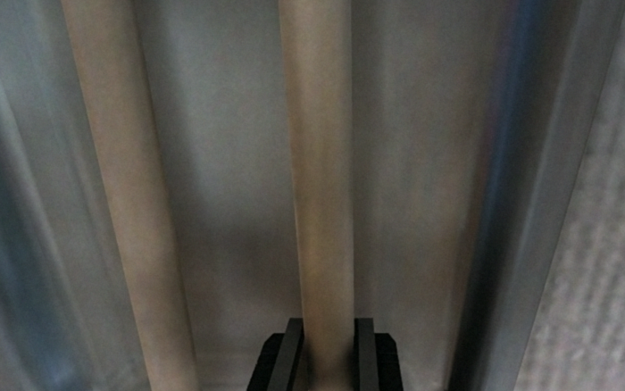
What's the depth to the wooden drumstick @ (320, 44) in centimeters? 8.9cm.
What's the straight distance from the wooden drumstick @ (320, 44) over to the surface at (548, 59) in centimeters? 5.7cm.
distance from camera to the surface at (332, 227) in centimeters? 10.5cm.
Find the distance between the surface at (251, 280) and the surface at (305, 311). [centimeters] 3.9cm.
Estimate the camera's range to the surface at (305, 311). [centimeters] 11.8cm.
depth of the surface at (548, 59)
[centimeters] 9.9cm.
